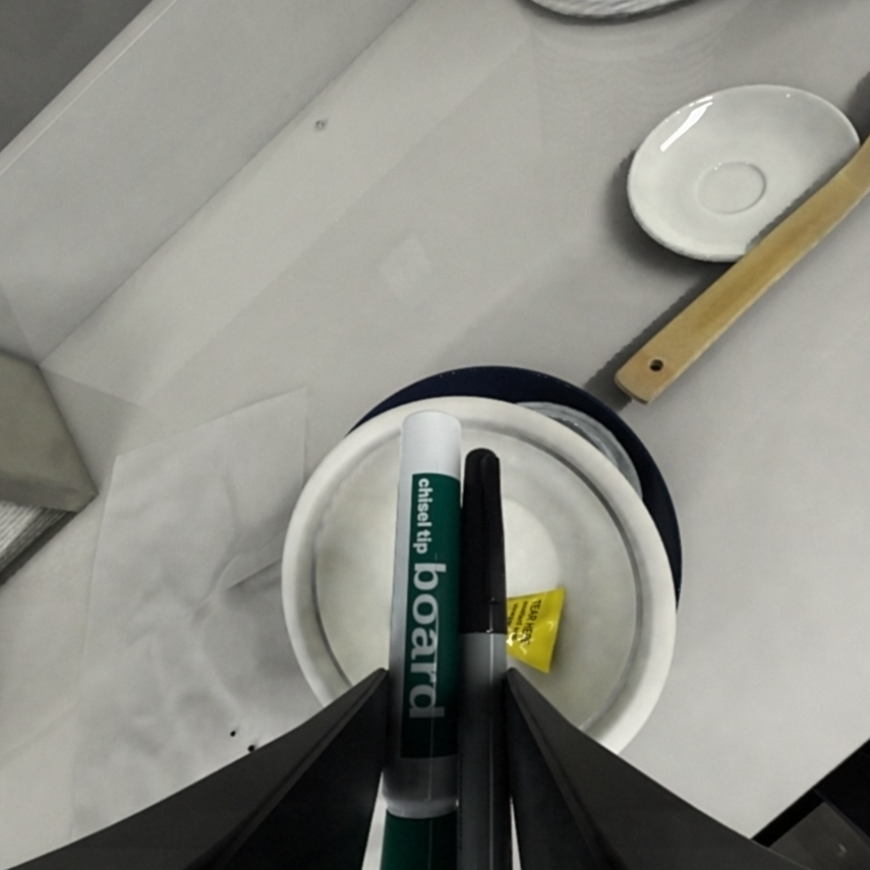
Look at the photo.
Side to side, the width of the green marker near [433, 597] is about 1.6 centimeters.
Of the napkin holder near [15, 464] and the green marker near [433, 597], the one in front from the camera's view is the green marker.
The object referred to as the green marker near [433, 597] is roughly 9.1 centimeters long.
